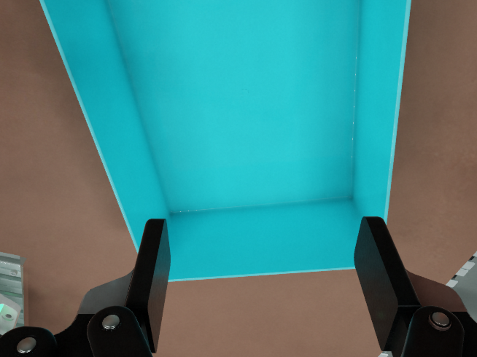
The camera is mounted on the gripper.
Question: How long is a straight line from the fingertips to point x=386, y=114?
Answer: 24.2 cm

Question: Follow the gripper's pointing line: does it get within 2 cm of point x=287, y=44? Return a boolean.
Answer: false

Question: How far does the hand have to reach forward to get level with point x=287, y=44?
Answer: 29.1 cm

